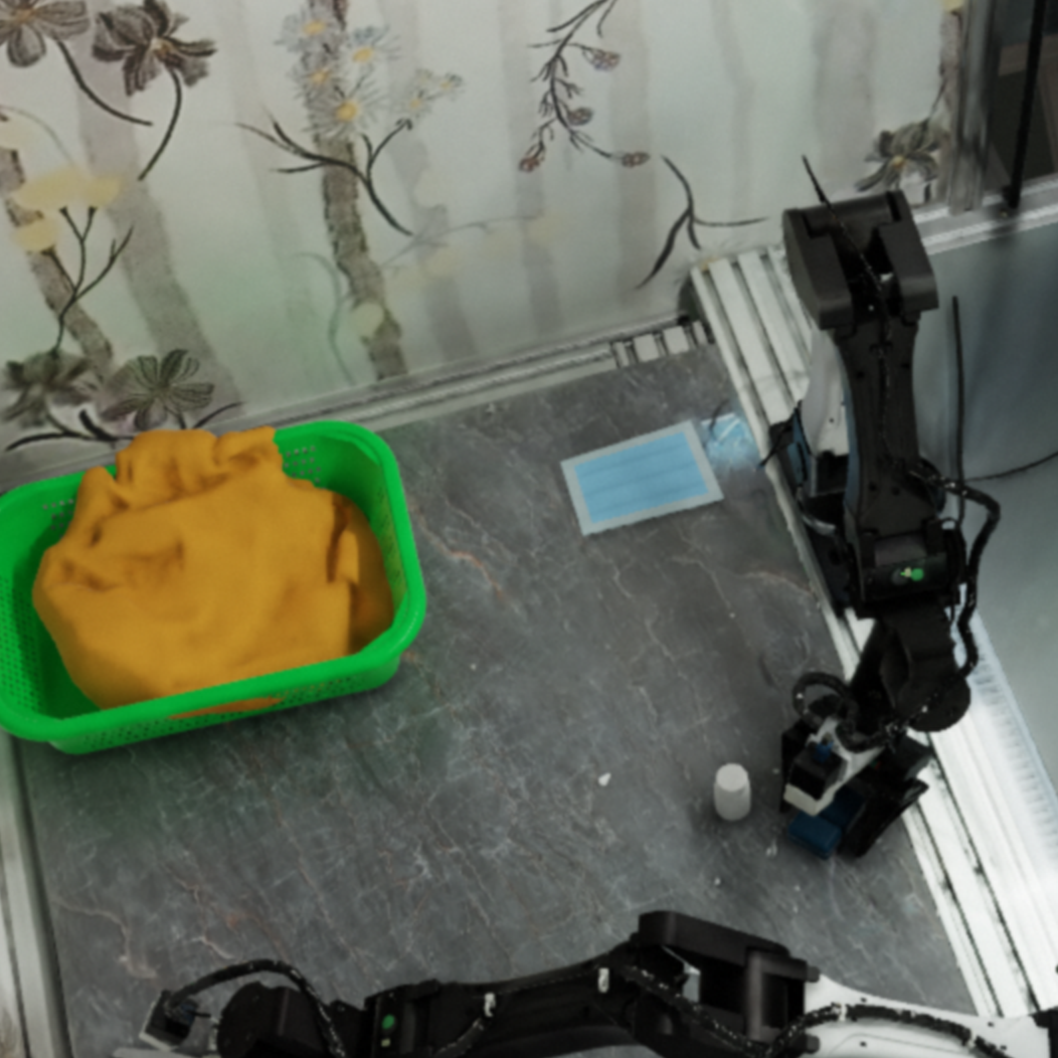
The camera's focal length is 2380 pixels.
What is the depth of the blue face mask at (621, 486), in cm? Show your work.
Physical size ≈ 13.2 cm
Opposite edges: (572, 502), (707, 459)
Apparent size = √((707 - 572)² + (502 - 459)²) = 142 px
Distance from the camera = focal length × physical size / apparent size = 2380 × 13.2 / 142 = 221.2 cm
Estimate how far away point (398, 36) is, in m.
1.969
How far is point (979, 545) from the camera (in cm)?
188.5
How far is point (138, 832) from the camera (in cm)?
203.0
